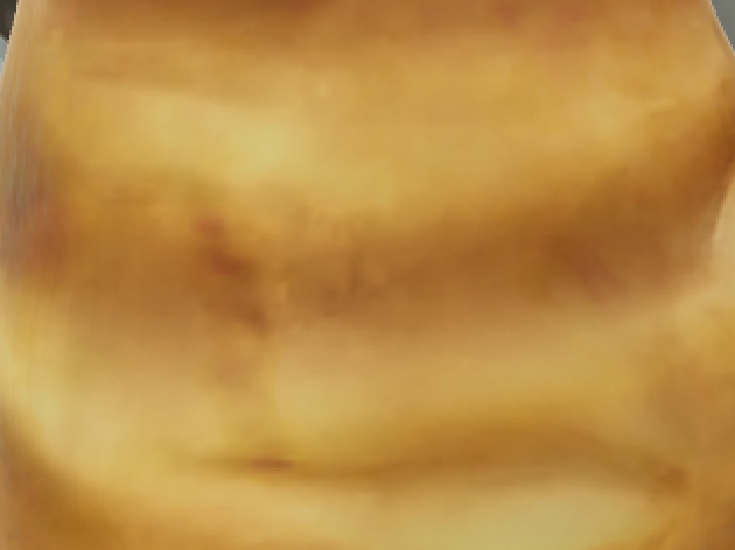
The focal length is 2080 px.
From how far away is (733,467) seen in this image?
0.504 ft

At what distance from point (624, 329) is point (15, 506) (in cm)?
5.0

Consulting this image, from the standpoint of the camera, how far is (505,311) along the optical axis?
0.468ft

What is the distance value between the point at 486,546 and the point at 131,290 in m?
0.031

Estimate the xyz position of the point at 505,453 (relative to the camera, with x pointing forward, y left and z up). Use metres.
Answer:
(0.146, -0.010, -0.013)

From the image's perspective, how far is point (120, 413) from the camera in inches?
5.91

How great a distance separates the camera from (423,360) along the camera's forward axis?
0.144 m

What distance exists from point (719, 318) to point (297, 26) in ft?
0.120

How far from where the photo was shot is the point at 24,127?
0.519 feet

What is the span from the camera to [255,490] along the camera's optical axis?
0.147m

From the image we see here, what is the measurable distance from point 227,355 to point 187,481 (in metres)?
0.010

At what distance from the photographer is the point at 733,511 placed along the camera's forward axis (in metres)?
0.158

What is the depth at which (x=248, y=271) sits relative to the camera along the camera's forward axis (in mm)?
143

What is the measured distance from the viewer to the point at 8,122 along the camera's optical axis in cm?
16.2

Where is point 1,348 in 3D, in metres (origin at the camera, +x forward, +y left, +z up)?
(0.159, 0.028, -0.006)

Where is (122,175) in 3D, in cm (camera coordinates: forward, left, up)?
(14.5, 1.7, 0.7)
